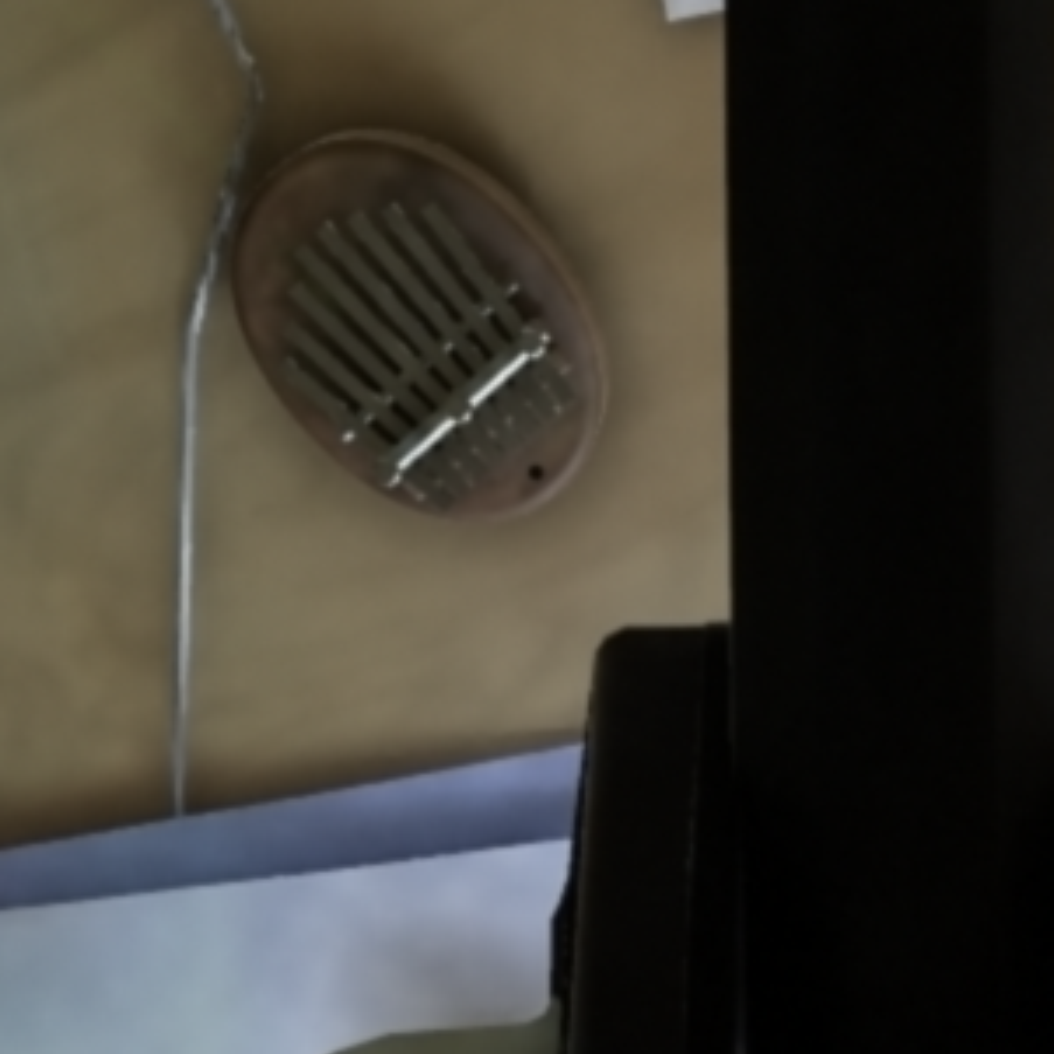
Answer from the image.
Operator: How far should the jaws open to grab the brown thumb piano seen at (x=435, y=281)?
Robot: 70 millimetres
